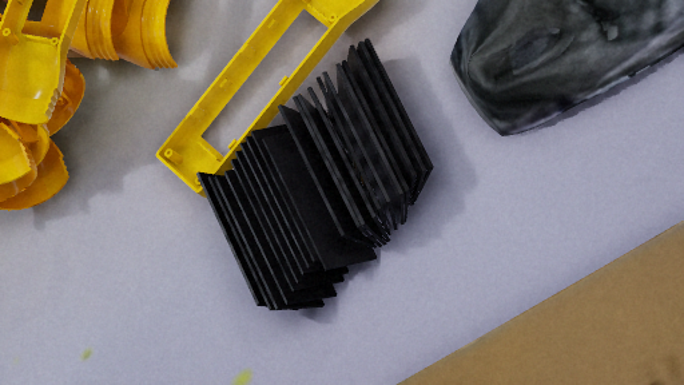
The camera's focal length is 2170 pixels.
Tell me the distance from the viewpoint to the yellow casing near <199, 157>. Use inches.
47.3 inches
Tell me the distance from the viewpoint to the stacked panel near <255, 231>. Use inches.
45.1 inches
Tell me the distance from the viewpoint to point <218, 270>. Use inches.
46.2 inches
